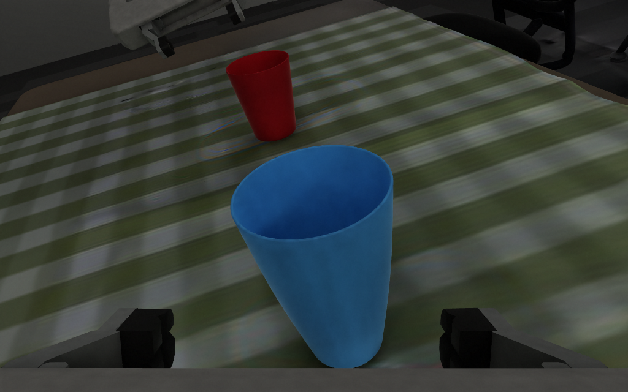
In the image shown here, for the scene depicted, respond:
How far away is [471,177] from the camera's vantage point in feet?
1.254

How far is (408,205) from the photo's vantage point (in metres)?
0.368

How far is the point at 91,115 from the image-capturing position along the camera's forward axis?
69.2cm

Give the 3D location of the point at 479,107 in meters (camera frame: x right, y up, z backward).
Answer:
(0.170, 0.091, -0.474)

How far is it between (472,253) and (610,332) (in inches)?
3.54

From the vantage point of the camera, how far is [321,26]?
33.74 inches

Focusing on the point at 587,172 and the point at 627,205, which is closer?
the point at 627,205

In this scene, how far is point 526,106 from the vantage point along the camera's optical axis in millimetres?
459

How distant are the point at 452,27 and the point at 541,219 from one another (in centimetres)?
124.7

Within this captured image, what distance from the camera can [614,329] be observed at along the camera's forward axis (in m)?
0.247

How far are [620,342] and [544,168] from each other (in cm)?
16.7

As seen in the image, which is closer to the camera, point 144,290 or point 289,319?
point 289,319

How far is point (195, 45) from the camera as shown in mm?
919

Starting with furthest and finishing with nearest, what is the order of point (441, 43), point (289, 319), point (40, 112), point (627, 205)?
point (40, 112), point (441, 43), point (627, 205), point (289, 319)

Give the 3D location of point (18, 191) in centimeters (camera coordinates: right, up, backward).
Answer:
(-33.6, 0.5, -52.8)

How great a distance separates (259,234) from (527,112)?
0.332 metres

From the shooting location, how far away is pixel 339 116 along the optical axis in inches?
20.68
